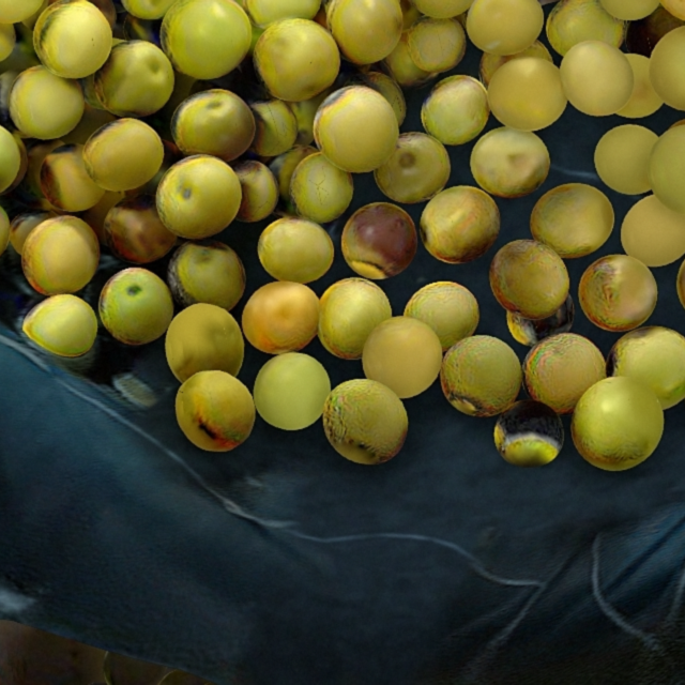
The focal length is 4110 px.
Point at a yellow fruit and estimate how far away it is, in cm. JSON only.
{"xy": [410, 367], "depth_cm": 165.6}
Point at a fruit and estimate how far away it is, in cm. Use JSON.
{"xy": [497, 379], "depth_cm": 165.7}
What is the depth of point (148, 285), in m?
1.677
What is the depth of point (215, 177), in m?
1.672
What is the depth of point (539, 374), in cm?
165.9
